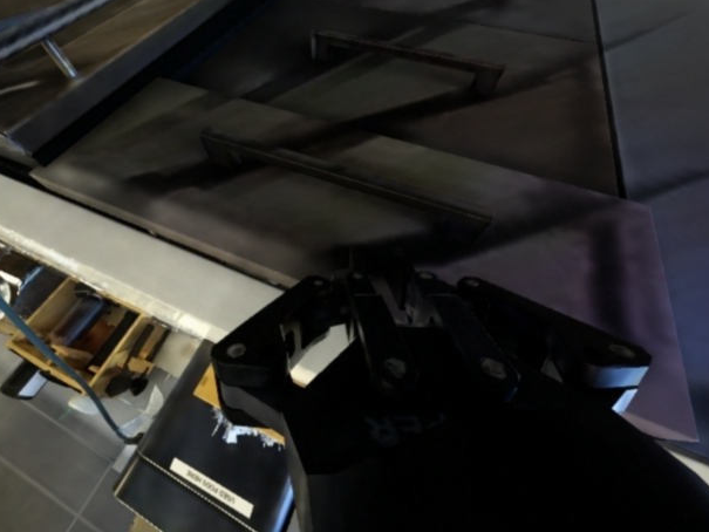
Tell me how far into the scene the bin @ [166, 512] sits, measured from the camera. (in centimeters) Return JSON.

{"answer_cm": 32.7}

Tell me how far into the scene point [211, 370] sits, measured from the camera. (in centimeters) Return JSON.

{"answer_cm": 31.6}

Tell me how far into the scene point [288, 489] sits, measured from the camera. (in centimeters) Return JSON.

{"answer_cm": 35.5}

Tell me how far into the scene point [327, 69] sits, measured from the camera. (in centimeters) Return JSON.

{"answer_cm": 31.2}

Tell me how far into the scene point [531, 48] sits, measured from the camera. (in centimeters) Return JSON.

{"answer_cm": 36.8}

